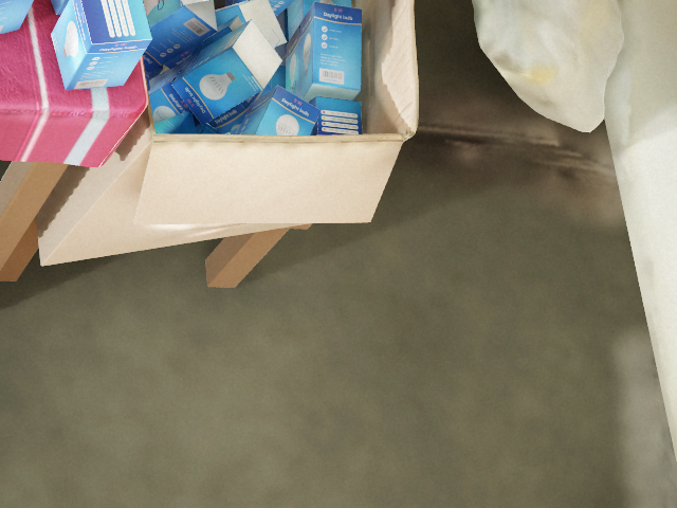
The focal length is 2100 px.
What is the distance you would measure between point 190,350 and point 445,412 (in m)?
0.407

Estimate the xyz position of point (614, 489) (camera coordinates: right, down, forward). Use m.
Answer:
(0.424, 0.362, 3.225)

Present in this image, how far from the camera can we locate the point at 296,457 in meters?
3.045

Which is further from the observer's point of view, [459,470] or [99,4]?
[459,470]

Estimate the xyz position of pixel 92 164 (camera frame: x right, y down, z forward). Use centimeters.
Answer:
(-27.7, -10.1, 236.5)

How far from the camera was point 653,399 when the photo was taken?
10.868 ft

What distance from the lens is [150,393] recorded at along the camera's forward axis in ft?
9.833

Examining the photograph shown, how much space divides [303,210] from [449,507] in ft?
2.554

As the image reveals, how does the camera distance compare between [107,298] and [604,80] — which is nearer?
[107,298]

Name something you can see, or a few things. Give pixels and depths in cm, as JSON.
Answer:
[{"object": "blue bulb box", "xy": [109, 36], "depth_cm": 215.3}]

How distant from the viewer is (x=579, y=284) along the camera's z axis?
334.1 cm

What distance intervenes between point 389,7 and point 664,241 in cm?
90.3

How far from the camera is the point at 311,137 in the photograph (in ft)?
7.823

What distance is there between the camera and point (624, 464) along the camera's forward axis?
127.91 inches

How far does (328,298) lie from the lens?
3.161 m

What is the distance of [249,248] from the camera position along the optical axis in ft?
9.708

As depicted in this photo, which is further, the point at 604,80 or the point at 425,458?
the point at 604,80

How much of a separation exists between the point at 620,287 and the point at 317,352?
0.551 metres
